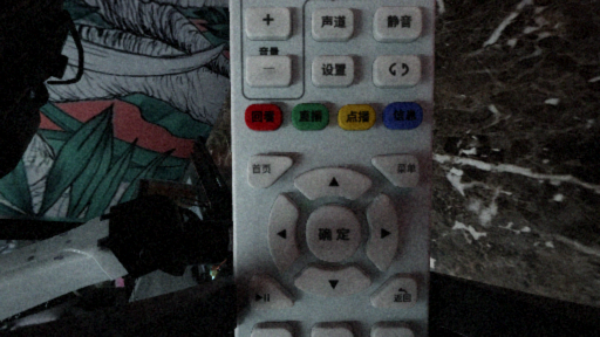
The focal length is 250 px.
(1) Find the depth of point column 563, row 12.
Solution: ~15.8 cm
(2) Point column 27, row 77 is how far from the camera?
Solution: ~17.7 cm
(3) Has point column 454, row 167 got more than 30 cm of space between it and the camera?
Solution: No
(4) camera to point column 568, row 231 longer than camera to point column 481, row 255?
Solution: No
